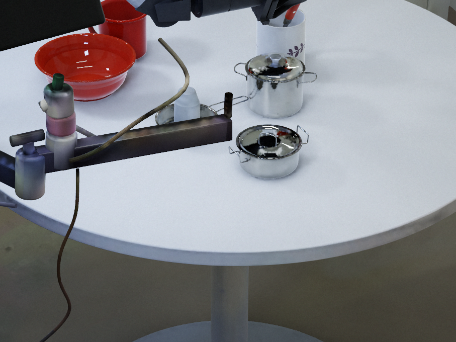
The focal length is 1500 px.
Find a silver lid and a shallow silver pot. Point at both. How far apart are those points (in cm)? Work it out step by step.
Silver lid: at (255, 67), depth ≈ 234.8 cm
Shallow silver pot: at (269, 169), depth ≈ 220.2 cm
Gap across the image ≈ 15.9 cm
Depth gap = 234.8 - 220.2 = 14.6 cm
Distance = √(gap across the image² + depth gap²) = √(15.9² + 14.6²) = 21.6 cm
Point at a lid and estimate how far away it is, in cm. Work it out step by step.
Location: (255, 141)
Edge pixels: (235, 142), (302, 142)
Span in the image = 302 - 235 = 67 px
True span ≈ 10.0 cm
Depth = focal length · true span / span in the image = 1500 · 10.0 / 67 = 223.9 cm
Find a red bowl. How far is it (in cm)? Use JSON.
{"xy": [77, 57], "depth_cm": 248.3}
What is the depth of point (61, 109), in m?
1.544
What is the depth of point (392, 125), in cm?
234.8
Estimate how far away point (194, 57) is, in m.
2.535
